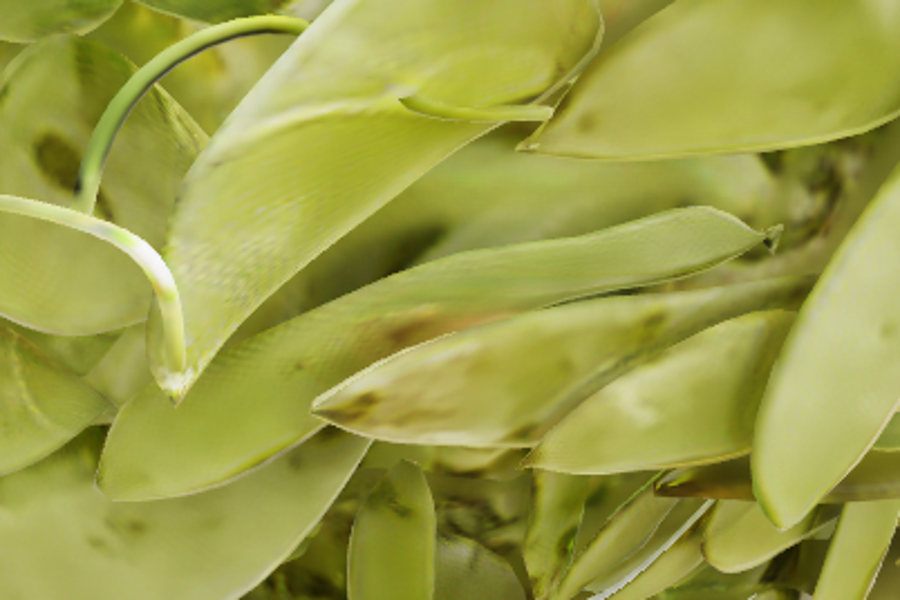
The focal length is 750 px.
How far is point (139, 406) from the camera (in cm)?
7.3
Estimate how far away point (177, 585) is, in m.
0.09
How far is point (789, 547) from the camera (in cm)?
13.0
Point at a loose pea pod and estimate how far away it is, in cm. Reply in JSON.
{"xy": [381, 536], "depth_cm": 10.8}
